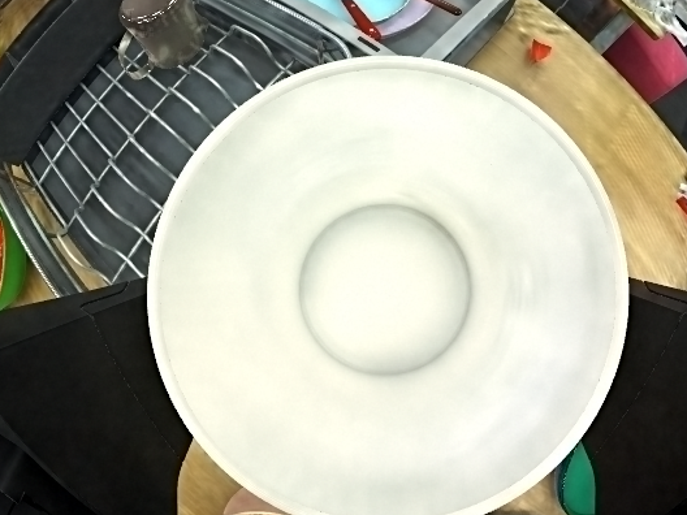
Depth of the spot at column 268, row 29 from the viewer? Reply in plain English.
Roughly 12.1 in from the viewpoint.

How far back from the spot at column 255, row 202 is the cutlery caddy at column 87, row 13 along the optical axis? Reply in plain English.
It's 7.3 in farther away.

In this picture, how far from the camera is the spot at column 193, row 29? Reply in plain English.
It's 11.9 in away.

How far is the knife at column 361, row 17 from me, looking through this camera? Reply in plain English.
About 13.8 in from the camera.

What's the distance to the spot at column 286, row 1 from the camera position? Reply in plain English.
I'd say 10.4 in.

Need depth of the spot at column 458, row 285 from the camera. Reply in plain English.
Somewhere near 4.8 in.

